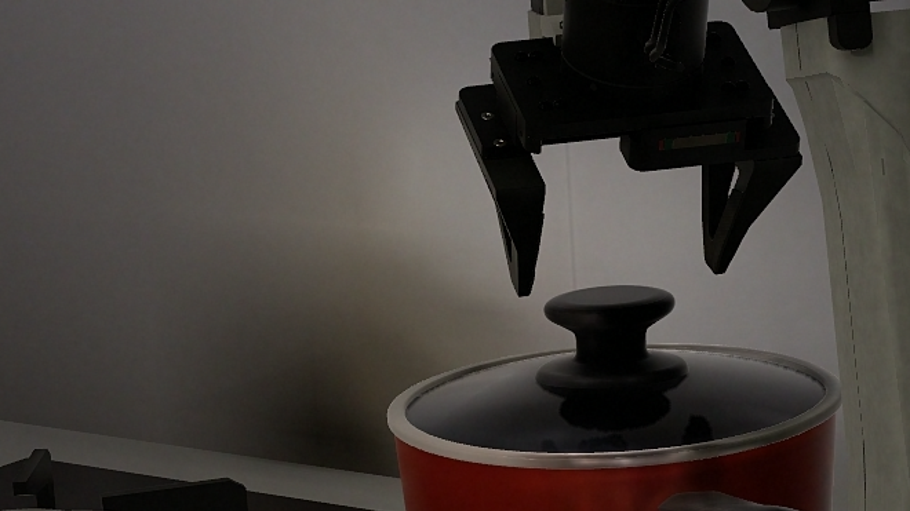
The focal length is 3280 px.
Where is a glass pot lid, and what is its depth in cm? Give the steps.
Position in the image: (705, 386)
Edge pixels: (417, 383), (825, 369)
Apparent size = √((825 - 417)² + (383 - 369)²) = 408 px
Actual size ≈ 17.7 cm
Distance = focal length · actual size / apparent size = 3280 · 17.7 / 408 = 142.3 cm
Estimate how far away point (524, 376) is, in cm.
138.8
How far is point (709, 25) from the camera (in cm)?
134.1
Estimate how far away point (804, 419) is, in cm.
133.3
